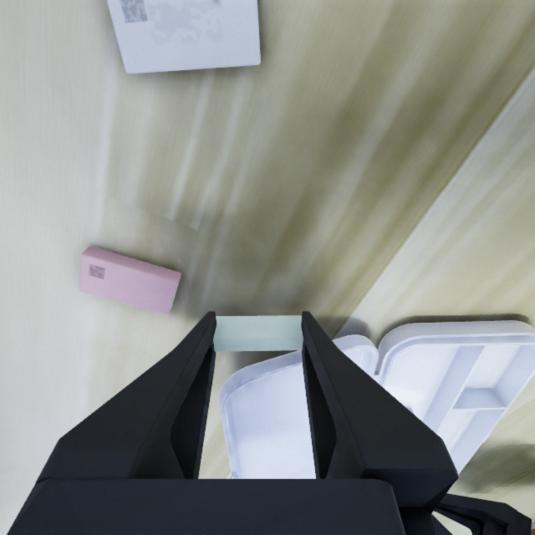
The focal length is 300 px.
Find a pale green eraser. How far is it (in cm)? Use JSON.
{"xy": [289, 336], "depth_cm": 13.2}
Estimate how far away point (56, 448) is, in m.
0.063
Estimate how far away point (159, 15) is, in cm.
8.9
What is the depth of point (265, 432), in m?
0.190
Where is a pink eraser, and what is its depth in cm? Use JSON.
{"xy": [120, 277], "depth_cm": 14.2}
